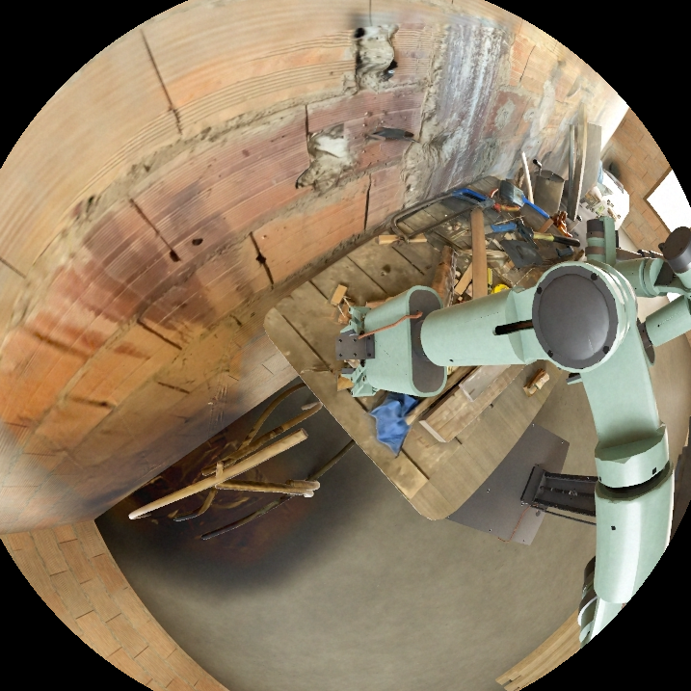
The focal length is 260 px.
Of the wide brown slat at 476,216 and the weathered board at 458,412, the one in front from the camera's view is the weathered board.
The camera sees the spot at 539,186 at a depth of 103.1 cm.
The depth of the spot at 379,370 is 27.1 cm.
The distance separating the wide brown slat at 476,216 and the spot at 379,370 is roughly 68.5 cm.
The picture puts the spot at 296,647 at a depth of 82.0 cm.
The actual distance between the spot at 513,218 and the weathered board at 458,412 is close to 70.5 cm.
